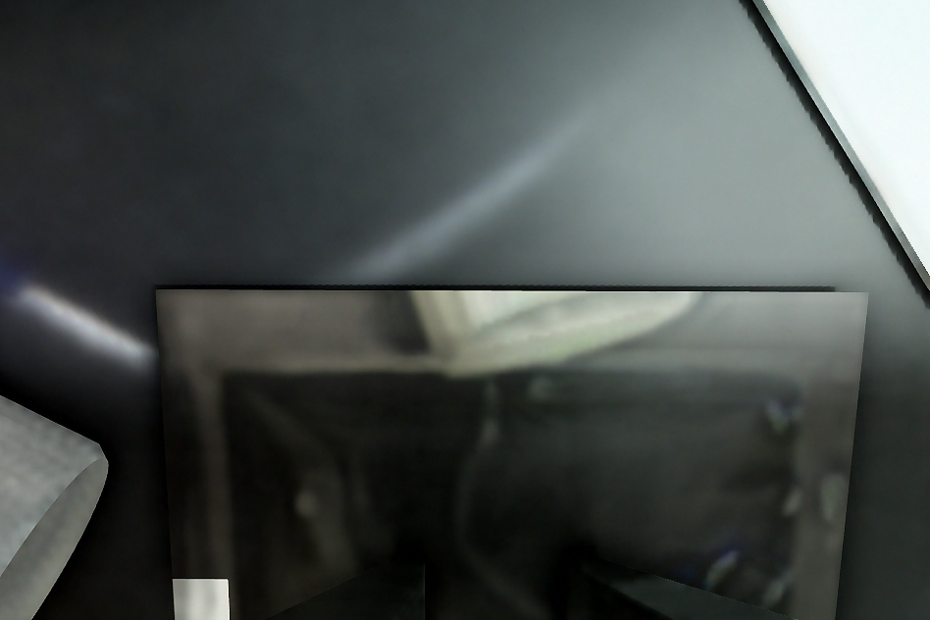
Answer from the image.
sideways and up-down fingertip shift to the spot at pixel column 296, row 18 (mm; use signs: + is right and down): [-23, -66]
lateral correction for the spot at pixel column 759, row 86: right
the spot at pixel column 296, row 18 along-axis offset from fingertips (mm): 8
